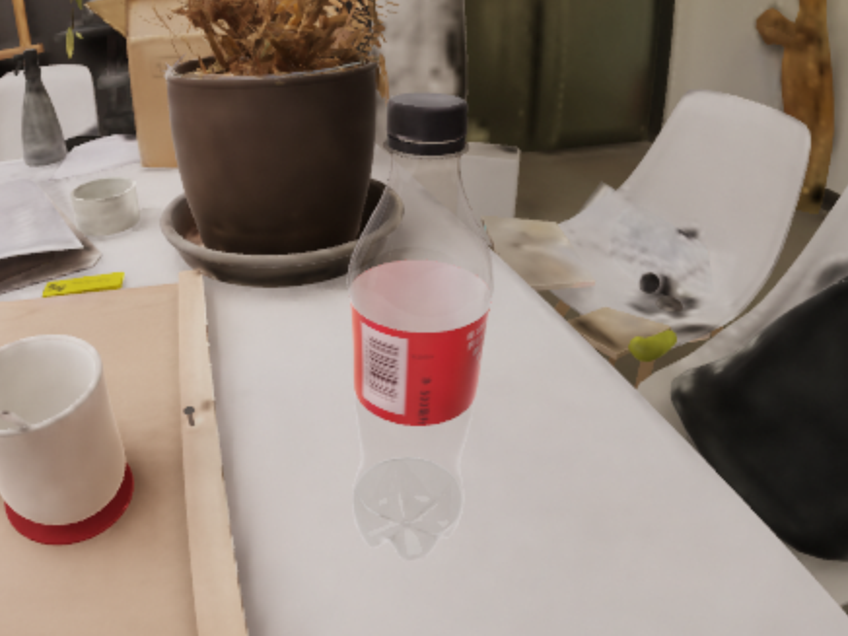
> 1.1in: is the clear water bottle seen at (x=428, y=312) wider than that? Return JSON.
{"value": true}
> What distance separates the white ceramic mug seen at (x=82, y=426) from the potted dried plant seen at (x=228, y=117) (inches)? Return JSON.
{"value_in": 12.6}
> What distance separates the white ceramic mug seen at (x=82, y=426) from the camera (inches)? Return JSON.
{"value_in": 11.0}
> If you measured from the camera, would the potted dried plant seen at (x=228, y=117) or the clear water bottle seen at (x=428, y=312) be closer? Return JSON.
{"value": "clear water bottle"}
